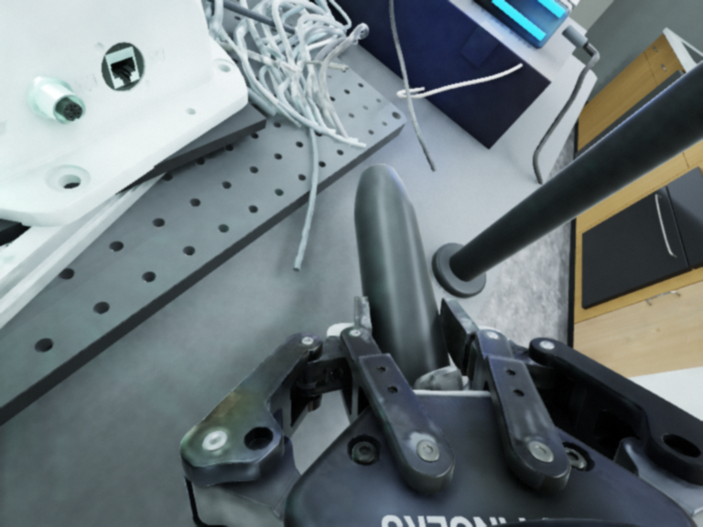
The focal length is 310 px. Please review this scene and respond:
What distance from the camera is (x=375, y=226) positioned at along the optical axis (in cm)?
17.4

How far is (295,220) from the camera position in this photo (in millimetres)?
242

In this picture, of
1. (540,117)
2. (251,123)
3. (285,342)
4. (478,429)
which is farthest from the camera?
(540,117)

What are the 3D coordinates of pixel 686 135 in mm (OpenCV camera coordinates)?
(142, -54, 132)

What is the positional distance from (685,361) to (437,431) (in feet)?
5.071

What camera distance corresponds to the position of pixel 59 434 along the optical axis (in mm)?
142

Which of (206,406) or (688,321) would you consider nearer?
(206,406)

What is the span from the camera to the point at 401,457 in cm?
6.6

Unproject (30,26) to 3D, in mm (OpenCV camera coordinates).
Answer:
(-116, -86, 113)

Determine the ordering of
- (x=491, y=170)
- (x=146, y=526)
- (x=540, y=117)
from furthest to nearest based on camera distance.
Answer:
(x=540, y=117) → (x=491, y=170) → (x=146, y=526)

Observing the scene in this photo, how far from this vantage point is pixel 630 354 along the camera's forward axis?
1262 millimetres

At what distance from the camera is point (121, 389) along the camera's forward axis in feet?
0.514

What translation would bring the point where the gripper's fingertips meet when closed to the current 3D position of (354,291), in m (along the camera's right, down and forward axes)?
(-0.025, -0.007, 0.060)

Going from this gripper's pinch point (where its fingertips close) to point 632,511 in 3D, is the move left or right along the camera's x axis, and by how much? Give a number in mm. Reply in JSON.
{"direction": "right", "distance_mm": 29}

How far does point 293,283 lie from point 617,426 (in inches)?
6.92

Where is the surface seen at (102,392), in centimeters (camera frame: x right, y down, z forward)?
(-12.3, 6.3, 15.4)

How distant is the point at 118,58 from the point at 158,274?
4.19 inches

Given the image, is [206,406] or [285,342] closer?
[285,342]

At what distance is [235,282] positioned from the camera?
0.203 m

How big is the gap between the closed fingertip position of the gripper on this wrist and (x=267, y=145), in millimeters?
170

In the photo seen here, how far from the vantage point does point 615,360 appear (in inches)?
51.19

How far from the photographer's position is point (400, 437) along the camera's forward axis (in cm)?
7.0

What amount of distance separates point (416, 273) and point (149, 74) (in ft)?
0.581

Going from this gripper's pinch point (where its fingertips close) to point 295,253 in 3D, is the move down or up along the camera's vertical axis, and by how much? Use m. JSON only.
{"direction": "up", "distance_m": 0.034}

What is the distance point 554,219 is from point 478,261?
62mm

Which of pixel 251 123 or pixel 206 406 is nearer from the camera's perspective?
pixel 206 406

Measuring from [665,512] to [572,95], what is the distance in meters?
0.411
